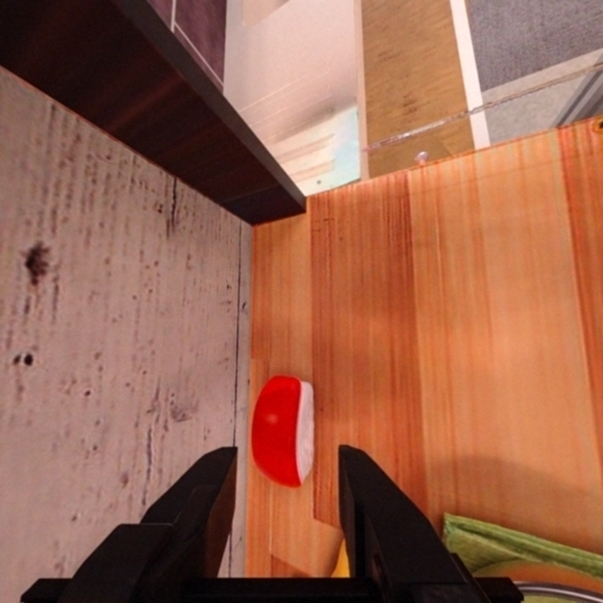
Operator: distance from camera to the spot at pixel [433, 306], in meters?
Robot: Close to 0.112 m.
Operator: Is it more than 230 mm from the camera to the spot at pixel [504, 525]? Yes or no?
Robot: No.
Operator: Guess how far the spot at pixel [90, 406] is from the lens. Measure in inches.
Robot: Roughly 3.1 in.
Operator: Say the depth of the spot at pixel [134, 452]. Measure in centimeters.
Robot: Estimated at 9.1 cm.
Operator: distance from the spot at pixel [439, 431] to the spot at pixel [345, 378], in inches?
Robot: Looks like 1.9 in.
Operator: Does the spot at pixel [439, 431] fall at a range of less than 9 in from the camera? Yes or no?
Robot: Yes.
